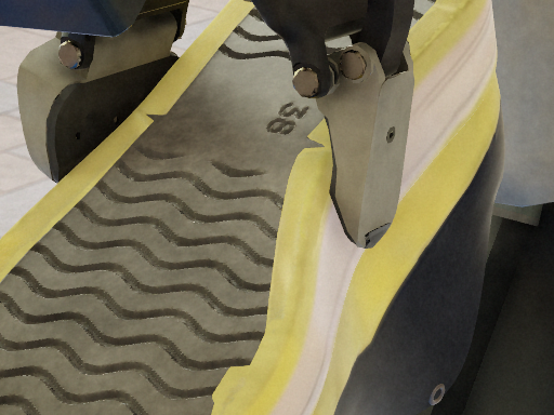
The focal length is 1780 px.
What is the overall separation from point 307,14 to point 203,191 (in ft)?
0.198

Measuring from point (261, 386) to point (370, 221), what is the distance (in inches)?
2.75

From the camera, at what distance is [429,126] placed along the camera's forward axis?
0.514 meters

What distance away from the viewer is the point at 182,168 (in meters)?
0.488

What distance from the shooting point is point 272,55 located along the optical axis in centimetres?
51.9

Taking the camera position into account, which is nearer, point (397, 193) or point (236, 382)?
point (236, 382)

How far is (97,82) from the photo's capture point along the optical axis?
1.651ft

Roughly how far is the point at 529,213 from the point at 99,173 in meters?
0.663

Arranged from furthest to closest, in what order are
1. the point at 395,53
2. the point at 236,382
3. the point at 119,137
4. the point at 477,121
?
the point at 477,121 > the point at 119,137 > the point at 395,53 > the point at 236,382

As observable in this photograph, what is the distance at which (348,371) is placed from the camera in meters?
0.484

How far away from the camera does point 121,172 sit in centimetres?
49.4

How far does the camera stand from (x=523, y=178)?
0.744 m

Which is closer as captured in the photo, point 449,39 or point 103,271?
point 103,271

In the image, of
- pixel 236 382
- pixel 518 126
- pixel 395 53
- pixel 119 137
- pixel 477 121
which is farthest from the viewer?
pixel 518 126

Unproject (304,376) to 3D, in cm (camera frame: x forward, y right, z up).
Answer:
(44.1, 0.7, -4.2)

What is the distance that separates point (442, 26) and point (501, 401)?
0.640 metres

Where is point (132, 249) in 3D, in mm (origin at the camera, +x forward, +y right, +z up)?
(470, -38, -11)

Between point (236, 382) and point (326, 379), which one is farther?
point (326, 379)

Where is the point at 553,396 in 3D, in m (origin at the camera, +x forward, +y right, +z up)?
(1.108, 0.172, -0.117)

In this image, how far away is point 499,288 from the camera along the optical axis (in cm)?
113.7

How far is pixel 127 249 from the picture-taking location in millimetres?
470

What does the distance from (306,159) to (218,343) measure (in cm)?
6.5

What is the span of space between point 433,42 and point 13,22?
0.506ft
